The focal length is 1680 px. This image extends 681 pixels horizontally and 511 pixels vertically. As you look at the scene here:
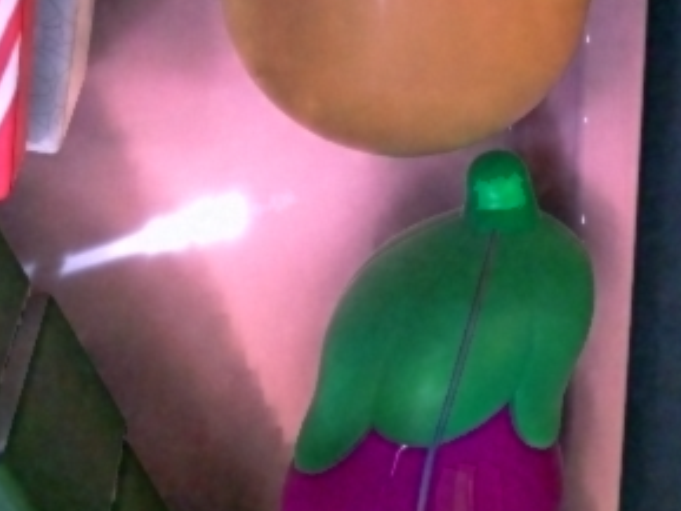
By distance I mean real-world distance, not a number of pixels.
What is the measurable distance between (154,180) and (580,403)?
0.058 metres

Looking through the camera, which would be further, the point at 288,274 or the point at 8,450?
the point at 288,274

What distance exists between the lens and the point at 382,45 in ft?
0.493

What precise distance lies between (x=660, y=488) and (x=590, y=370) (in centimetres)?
3.2

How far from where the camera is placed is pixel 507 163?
183mm

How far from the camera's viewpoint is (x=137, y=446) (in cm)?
21.7

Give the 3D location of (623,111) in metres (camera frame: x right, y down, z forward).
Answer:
(0.031, -0.016, 0.185)

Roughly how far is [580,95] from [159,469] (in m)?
0.076

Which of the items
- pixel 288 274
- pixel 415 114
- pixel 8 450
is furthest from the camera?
pixel 288 274

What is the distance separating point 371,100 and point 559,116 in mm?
41

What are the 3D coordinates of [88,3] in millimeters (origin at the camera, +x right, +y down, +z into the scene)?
(-27, -27, 178)

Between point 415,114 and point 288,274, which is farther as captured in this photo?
point 288,274

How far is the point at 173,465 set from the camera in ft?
0.718

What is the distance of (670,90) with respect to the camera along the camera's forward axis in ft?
0.648

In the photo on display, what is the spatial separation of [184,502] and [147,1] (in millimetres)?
70

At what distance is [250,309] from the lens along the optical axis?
0.208 m

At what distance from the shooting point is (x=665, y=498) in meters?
0.225

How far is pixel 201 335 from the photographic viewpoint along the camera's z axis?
0.210 m

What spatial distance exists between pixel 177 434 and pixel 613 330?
58 millimetres

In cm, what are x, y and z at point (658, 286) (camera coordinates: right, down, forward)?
(4.0, 0.4, 21.0)

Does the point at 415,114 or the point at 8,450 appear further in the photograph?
the point at 8,450

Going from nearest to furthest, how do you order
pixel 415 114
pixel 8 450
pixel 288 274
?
1. pixel 415 114
2. pixel 8 450
3. pixel 288 274

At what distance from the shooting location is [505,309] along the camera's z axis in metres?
0.177
